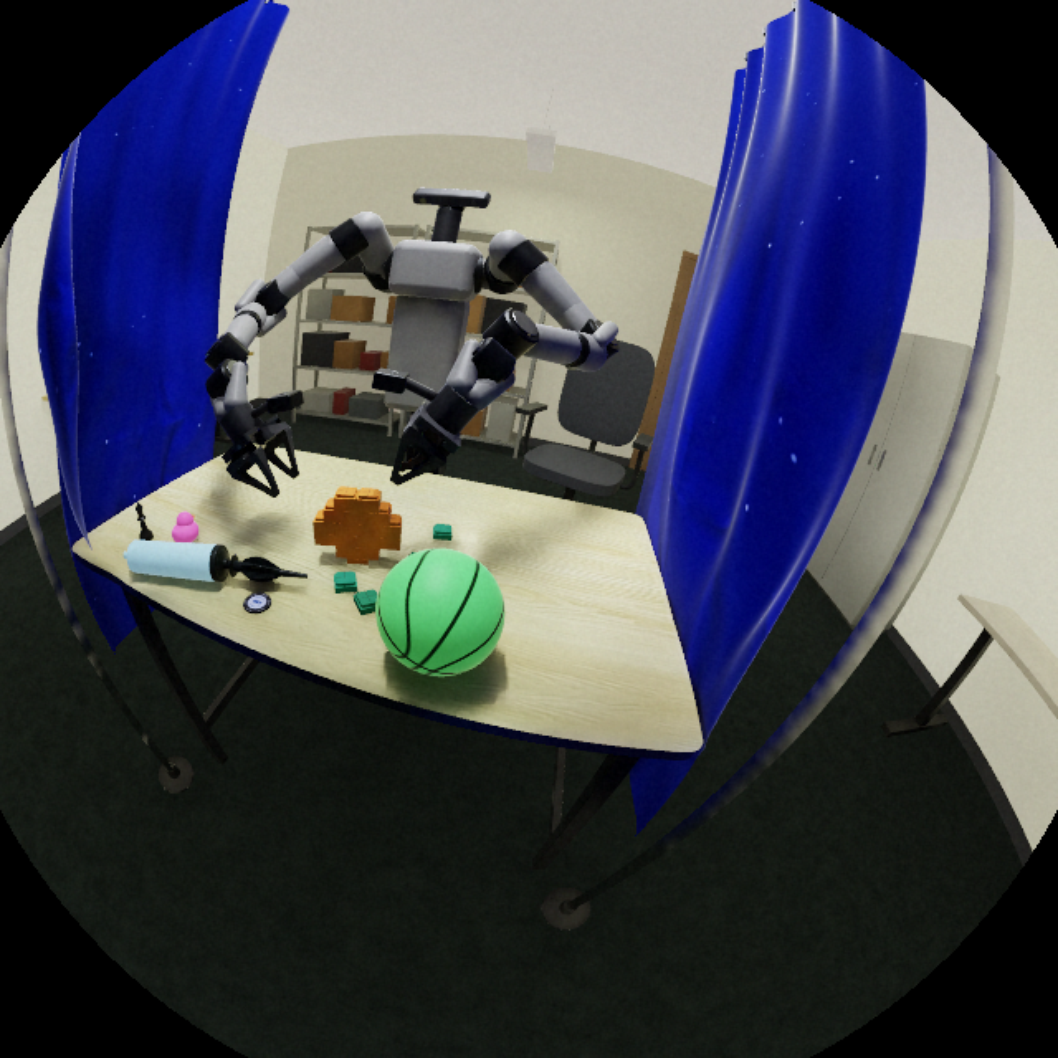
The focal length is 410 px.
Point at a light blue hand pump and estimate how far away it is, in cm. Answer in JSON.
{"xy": [181, 554], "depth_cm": 41.6}
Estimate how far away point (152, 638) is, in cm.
56.5
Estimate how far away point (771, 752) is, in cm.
30.7
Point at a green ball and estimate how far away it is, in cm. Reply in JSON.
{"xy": [448, 625], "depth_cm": 35.8}
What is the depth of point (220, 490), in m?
0.664
